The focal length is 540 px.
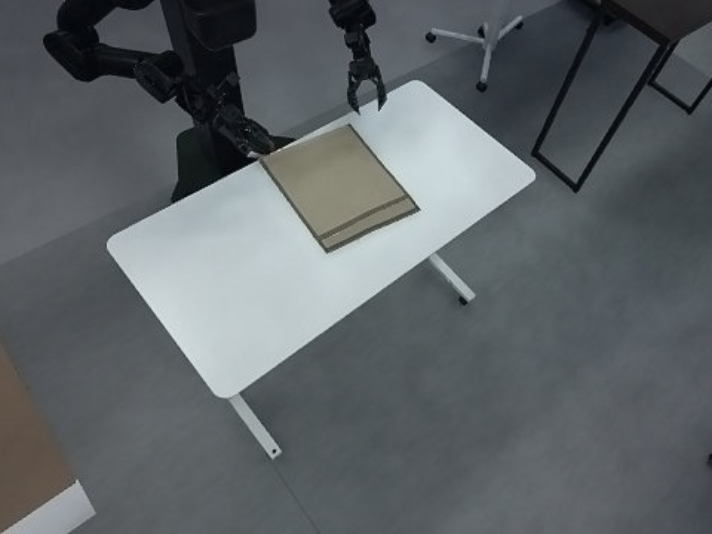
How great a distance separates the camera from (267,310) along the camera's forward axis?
4.738 feet

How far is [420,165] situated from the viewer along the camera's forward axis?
1.749 m

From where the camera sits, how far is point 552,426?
6.945ft

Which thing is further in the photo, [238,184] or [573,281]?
[573,281]

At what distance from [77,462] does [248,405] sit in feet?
1.952

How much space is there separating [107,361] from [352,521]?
43.67 inches

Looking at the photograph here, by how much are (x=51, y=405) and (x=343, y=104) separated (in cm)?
198.8

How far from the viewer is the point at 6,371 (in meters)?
2.123

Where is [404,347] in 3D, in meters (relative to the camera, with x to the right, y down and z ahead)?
(0.203, 0.337, 2.263)

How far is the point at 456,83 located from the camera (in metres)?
3.178

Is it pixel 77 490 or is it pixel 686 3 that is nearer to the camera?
pixel 77 490

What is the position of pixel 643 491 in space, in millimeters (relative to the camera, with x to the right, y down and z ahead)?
(1090, 854, 2000)

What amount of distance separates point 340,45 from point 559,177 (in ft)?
5.011

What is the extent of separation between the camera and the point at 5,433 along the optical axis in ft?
6.576

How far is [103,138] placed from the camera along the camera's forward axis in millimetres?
2772

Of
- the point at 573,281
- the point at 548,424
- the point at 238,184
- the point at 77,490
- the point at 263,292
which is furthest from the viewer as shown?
the point at 573,281

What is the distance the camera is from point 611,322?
2.382 metres
